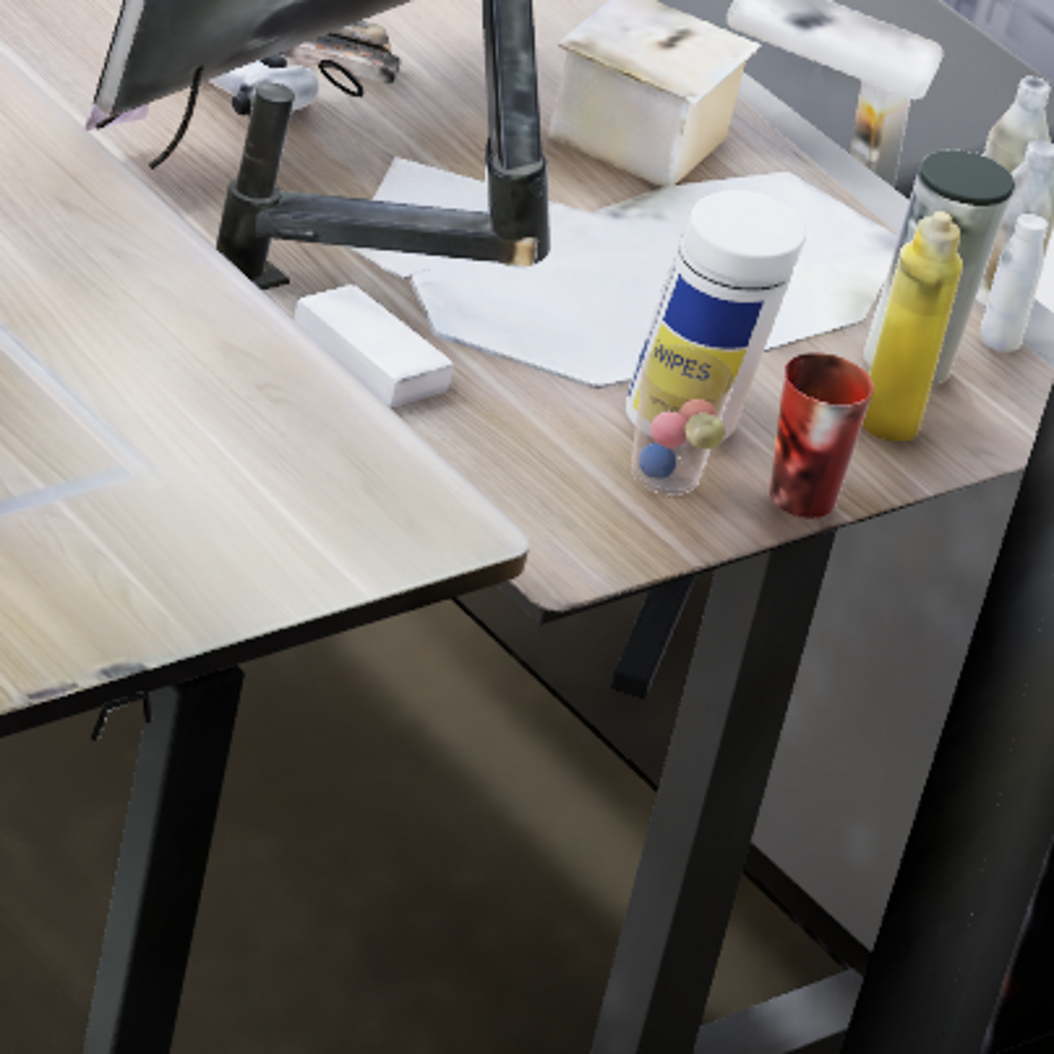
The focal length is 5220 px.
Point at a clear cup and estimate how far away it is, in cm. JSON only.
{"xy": [674, 408], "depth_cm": 448.1}
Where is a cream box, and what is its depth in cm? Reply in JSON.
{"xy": [637, 69], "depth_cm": 492.9}
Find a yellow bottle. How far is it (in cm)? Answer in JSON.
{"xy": [903, 324], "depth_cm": 459.9}
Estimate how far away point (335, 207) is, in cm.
468.1
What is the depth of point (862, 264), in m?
4.894
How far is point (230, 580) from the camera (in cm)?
424.2
